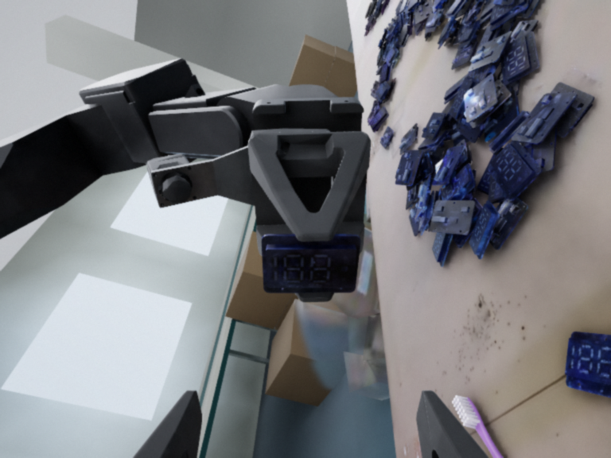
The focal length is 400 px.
Query: Distance between the dark blue display board located at (289, 262) and pixel (286, 252) please
Give it in millimetres.
Result: 6 mm
Query: Distance between pixel (266, 217) and pixel (585, 192) please
A: 217 mm
B: 154 mm
Result: A
Query: Distance between pixel (245, 133) and pixel (607, 7) please
A: 296 mm
B: 426 mm
Result: A
Query: Distance between pixel (513, 164) and pixel (488, 257) please
A: 82 mm
B: 117 mm
Result: A
Query: pixel (488, 257) vs pixel (286, 252), which is further away
A: pixel (488, 257)
B: pixel (286, 252)
Result: A
Query: Okay, the dark blue display board located at (289, 262) versus pixel (607, 7): which one's closer to the camera?
A: the dark blue display board located at (289, 262)
B: pixel (607, 7)
Result: A
Query: How far away from the viewer does pixel (585, 192) sit?
A: 272 mm
B: 557 mm
C: 2336 mm
D: 1141 mm
Result: A
Query: For this photo, is pixel (266, 217) or pixel (245, 133) closer to the camera?
A: pixel (266, 217)
B: pixel (245, 133)
Result: A
